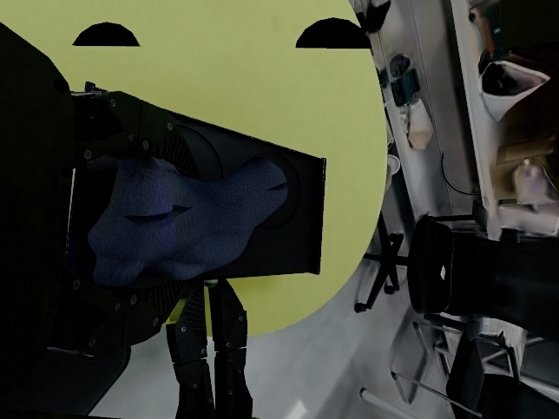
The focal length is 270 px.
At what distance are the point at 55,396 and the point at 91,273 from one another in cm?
56.1

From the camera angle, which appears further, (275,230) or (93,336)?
(275,230)

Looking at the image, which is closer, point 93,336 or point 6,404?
point 93,336

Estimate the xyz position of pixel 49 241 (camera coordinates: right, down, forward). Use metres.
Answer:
(-0.059, 0.008, 0.067)

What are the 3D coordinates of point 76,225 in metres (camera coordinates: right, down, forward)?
(-0.132, 0.010, 0.172)

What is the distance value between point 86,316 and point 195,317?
0.15 m

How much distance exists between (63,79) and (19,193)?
0.105 ft

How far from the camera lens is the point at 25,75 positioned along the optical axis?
0.196ft

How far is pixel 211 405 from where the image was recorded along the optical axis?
0.771 ft

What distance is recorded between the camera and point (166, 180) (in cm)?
14.6

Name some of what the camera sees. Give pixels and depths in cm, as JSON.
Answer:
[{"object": "dark blue cloth", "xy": [170, 241], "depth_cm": 14.9}]

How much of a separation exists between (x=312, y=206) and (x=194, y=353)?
19.9cm

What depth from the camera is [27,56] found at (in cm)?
6.0

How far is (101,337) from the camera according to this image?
10.7 centimetres

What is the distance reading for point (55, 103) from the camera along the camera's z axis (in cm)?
6.8

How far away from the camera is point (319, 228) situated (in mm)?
325

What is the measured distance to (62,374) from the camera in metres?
0.53
